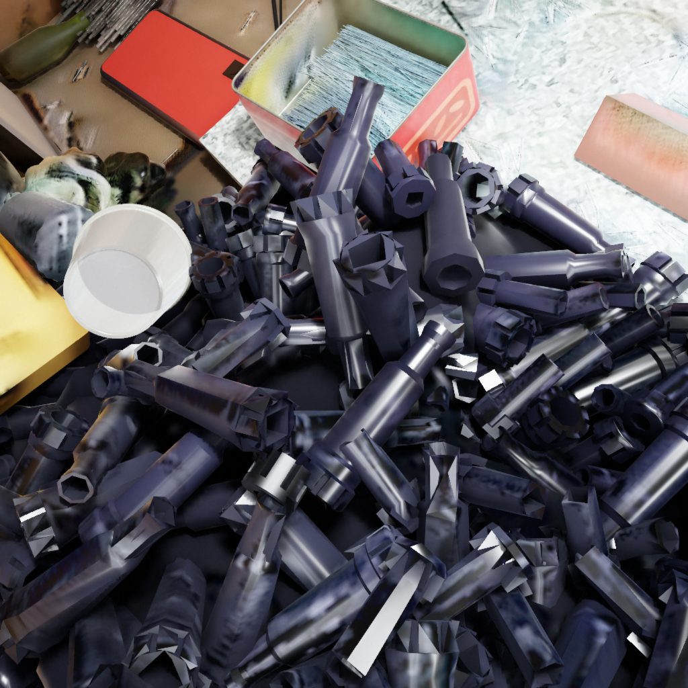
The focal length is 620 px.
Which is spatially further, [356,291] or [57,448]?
[57,448]

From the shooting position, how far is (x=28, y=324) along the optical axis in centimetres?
34.3

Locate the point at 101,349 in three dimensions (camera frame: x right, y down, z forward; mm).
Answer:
(-138, 3, 351)

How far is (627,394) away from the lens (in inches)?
10.34

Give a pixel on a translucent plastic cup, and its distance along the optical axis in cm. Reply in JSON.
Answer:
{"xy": [146, 249], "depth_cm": 29.2}

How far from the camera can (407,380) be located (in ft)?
0.72

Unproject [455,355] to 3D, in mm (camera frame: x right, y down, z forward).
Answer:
(46, 5, 256)

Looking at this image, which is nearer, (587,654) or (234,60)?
(587,654)

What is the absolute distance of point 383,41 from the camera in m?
0.40

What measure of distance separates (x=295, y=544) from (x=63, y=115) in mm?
503

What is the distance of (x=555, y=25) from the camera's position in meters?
0.39

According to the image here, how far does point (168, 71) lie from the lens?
20.26 inches

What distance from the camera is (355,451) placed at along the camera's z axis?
212 millimetres

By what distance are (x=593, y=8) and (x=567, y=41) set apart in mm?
27

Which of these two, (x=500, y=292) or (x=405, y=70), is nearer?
(x=500, y=292)

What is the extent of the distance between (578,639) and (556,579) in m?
0.03

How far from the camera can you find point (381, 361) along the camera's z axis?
0.25m

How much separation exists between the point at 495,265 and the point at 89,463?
0.20 meters

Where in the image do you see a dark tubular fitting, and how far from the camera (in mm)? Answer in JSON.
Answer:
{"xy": [323, 458], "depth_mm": 213}
